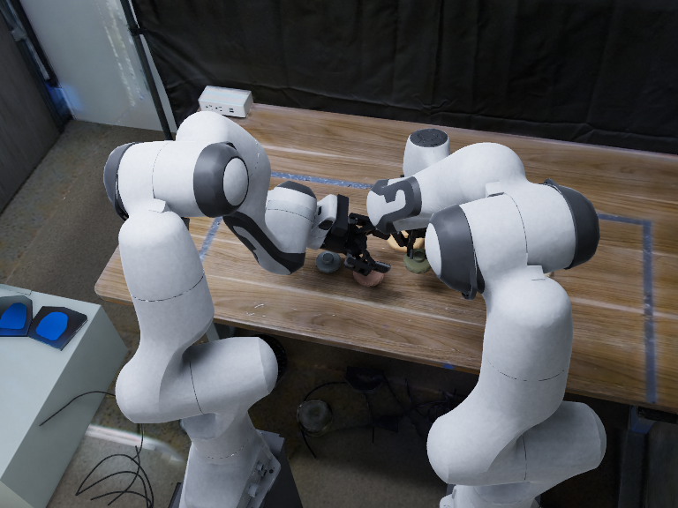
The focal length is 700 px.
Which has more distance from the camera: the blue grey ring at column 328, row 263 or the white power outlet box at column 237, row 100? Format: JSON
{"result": "white power outlet box"}
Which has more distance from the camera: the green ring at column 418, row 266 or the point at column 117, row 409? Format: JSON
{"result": "point at column 117, row 409"}
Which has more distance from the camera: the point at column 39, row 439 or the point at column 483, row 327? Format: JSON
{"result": "point at column 39, row 439"}
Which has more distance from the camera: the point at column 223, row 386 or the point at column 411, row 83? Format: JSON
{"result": "point at column 411, row 83"}
